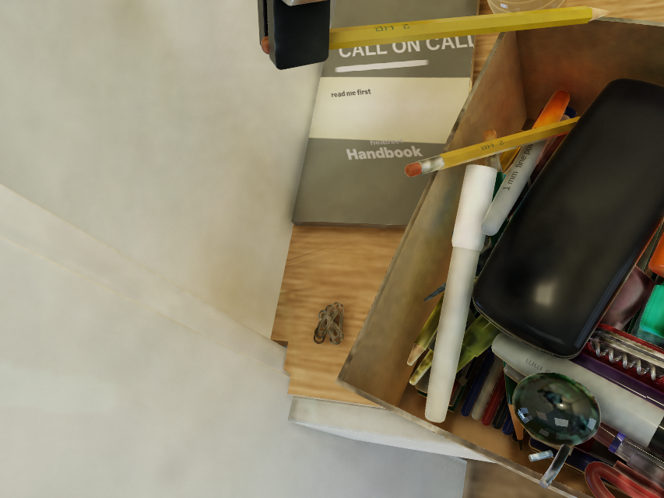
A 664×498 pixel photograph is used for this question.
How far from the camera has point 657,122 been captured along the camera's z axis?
319 millimetres

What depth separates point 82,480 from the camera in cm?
26.2

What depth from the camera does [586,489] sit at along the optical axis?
13.32 inches

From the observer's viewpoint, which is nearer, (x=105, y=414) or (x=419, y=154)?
(x=105, y=414)

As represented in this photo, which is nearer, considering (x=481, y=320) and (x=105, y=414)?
(x=105, y=414)

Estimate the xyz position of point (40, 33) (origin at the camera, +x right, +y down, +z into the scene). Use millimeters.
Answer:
(-120, -89, 261)

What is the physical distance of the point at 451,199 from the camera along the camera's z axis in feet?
1.181

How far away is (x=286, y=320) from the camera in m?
0.448

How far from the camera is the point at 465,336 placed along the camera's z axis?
33.6 cm

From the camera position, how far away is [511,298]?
0.307 m

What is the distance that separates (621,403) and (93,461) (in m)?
0.233

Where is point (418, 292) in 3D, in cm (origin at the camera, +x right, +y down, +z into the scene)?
(5.0, 2.5, 36.2)

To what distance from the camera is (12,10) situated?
0.817ft

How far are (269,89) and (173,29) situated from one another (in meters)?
0.106

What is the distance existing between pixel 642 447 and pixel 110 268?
0.821 feet

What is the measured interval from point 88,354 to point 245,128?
198 millimetres

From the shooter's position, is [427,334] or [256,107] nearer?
[427,334]
